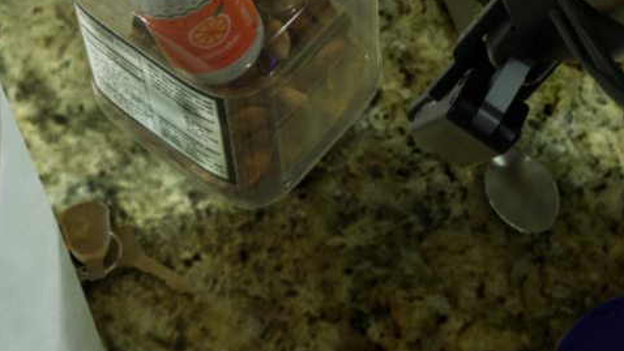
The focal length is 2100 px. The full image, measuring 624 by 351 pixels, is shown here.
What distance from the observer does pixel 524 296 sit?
3.312ft

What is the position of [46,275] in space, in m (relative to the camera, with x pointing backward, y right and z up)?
(-0.829, -0.105, -0.040)

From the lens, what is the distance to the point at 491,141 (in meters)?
0.780

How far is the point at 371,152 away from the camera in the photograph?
104.8 cm

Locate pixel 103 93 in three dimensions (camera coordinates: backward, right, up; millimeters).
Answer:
(-1028, -102, 40)

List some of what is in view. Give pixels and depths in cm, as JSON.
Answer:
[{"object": "clear jar", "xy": [272, 107], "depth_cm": 95.1}, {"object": "metal spoon", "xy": [521, 197], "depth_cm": 102.8}]

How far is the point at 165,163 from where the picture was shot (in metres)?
1.050

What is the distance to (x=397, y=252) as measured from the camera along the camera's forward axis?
3.355 feet

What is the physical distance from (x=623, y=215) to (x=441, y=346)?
0.112m

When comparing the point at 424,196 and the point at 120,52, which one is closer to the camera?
the point at 120,52

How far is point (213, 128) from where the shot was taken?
3.150ft

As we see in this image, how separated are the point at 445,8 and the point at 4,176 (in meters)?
0.391

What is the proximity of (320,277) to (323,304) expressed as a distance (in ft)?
0.047

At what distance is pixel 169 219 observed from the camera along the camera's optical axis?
1036 millimetres

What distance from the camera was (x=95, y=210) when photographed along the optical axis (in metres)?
1.035

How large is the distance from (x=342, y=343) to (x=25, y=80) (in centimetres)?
21.9
